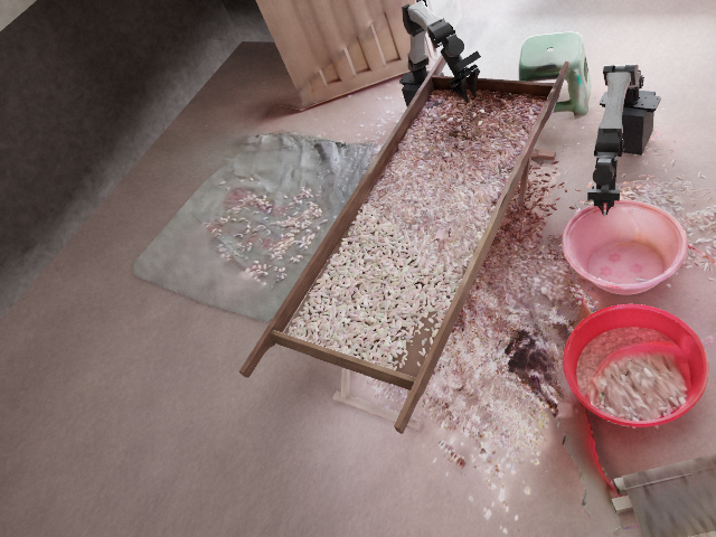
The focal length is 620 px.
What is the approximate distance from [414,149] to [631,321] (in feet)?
3.066

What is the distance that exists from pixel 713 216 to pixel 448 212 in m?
0.906

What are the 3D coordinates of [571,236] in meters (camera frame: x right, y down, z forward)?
(0.709, -0.106, 2.072)

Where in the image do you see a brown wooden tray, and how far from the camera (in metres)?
(422,378), 1.628 metres

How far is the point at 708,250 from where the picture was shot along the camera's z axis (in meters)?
2.029

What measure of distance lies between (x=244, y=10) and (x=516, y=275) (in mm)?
2466

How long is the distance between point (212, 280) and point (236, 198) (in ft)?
1.545

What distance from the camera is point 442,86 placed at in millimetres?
2422

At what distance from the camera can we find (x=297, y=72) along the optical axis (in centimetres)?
303.5

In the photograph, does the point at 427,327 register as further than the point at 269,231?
No

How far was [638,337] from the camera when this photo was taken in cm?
186.0

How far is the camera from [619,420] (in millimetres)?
1668

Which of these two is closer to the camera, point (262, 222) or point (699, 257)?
point (699, 257)

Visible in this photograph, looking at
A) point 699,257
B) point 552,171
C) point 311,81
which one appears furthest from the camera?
point 311,81

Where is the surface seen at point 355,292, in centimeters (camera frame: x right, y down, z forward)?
(-0.9, 7.5, 194.5)

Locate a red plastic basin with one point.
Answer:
(647, 320)

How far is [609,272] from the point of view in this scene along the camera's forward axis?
2089 millimetres

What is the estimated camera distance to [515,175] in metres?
1.974

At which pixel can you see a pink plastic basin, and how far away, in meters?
[644, 227], 2.096 meters

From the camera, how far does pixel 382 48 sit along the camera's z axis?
3011 mm
